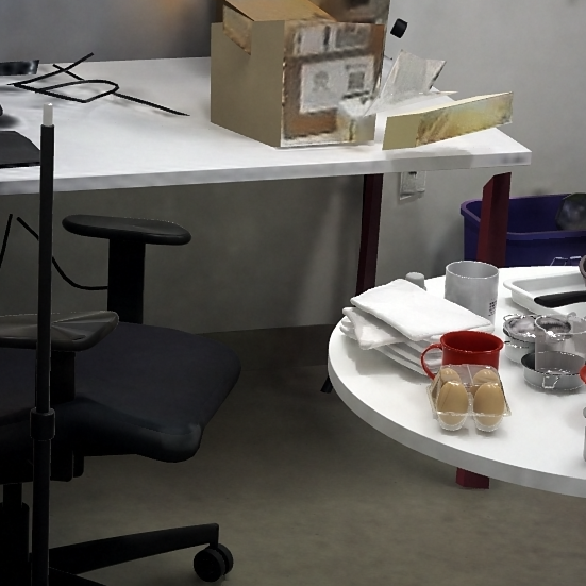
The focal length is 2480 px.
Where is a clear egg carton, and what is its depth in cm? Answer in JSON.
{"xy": [486, 407], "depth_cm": 340.8}
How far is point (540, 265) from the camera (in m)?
5.43
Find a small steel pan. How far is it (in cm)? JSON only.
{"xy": [536, 379], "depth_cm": 359.1}
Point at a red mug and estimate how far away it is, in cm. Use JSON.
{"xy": [464, 350], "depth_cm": 358.6}
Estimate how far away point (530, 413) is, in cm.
350.5
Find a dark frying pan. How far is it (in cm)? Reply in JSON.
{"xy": [540, 300], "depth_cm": 368.6}
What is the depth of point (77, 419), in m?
3.94
